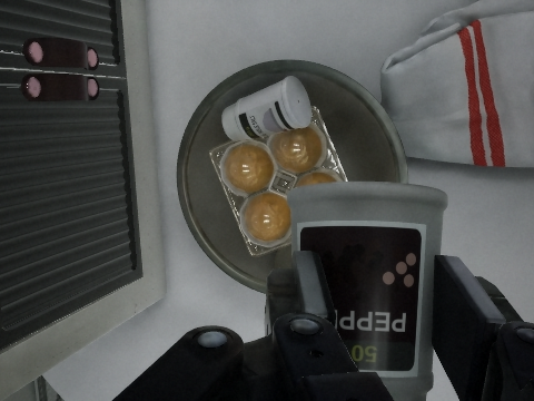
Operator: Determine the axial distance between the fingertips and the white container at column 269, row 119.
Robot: 34.7 centimetres
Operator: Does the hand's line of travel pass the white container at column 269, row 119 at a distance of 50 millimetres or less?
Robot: yes
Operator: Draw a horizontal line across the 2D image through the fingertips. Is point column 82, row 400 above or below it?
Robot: below
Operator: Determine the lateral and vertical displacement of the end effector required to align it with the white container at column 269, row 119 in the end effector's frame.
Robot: 0.9 centimetres to the left and 2.2 centimetres down
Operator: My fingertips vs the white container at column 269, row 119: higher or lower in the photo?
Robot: lower
